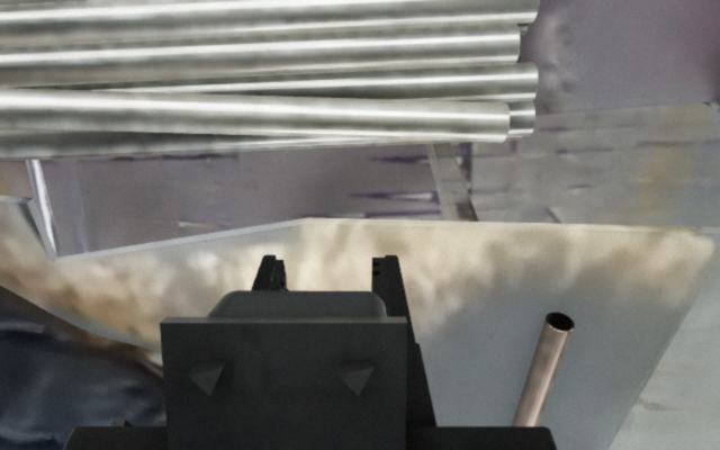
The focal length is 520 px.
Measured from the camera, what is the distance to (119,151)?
0.205 metres

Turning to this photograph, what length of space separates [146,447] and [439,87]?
0.149m

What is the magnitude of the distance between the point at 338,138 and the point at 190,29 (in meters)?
0.064

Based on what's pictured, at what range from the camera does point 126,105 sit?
0.592 ft

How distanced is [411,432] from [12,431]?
0.904 feet

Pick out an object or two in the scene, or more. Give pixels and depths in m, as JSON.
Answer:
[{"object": "bright steel rod", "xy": [218, 116], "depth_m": 0.181}]

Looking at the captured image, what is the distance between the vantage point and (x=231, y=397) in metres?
0.059

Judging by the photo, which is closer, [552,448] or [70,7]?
[552,448]

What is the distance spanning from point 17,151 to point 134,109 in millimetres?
61

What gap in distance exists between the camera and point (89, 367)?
0.271 m

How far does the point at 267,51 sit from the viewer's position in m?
0.183

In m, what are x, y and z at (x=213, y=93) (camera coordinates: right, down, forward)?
(-0.054, -0.048, 0.191)

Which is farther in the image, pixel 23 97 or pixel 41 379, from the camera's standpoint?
pixel 41 379

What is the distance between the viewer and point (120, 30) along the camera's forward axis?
17.9 cm

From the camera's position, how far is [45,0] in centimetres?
17.6

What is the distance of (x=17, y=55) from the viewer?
7.29 inches

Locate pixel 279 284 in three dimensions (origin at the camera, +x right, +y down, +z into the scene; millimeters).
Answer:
(-22, 16, 140)
